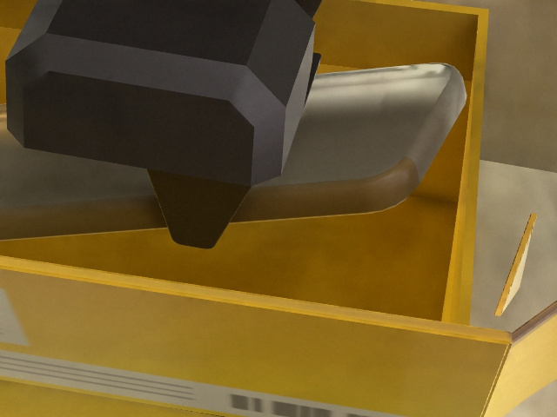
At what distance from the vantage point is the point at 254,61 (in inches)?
18.46

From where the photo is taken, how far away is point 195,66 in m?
0.467

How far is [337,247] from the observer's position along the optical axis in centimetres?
71.4

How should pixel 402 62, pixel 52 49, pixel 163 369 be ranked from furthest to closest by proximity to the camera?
pixel 402 62 > pixel 163 369 > pixel 52 49

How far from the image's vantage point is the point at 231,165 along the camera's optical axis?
0.475 meters

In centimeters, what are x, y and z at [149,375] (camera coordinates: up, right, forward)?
(-4.1, -3.1, 54.0)

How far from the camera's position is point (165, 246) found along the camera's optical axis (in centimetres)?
71.1

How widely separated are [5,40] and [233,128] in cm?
24.1

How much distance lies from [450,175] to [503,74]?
1.46 inches

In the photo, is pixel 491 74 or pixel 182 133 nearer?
pixel 182 133

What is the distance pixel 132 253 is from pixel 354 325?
0.777ft

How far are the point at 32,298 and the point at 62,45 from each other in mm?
63

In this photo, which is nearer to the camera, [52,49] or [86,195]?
[52,49]

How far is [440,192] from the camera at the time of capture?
725 millimetres

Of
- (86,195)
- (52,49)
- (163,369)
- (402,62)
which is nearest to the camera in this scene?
(52,49)

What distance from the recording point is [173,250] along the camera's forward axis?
710 mm

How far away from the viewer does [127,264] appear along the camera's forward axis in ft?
2.313

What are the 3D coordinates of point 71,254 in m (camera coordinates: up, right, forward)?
(-0.015, -0.066, 0.707)

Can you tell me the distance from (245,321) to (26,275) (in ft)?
0.161

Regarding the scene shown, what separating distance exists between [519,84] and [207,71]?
266mm

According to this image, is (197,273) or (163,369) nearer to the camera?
(163,369)

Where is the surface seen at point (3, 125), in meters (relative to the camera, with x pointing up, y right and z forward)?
(0.023, -0.077, 0.625)

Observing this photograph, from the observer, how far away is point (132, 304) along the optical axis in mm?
492
